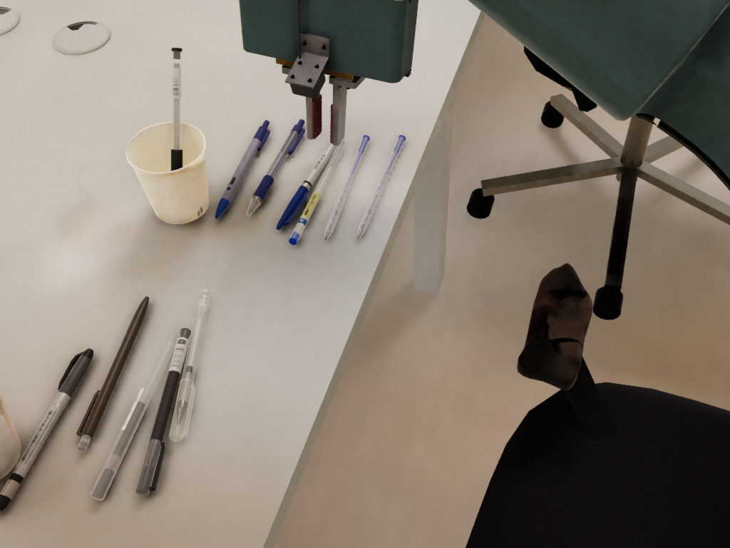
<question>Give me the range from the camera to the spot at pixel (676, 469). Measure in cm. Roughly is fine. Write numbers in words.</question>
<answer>Eighty-eight centimetres</answer>
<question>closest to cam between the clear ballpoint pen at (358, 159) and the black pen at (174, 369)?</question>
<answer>The black pen</answer>
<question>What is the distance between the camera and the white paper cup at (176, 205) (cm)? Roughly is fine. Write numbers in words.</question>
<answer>Seventy-four centimetres</answer>
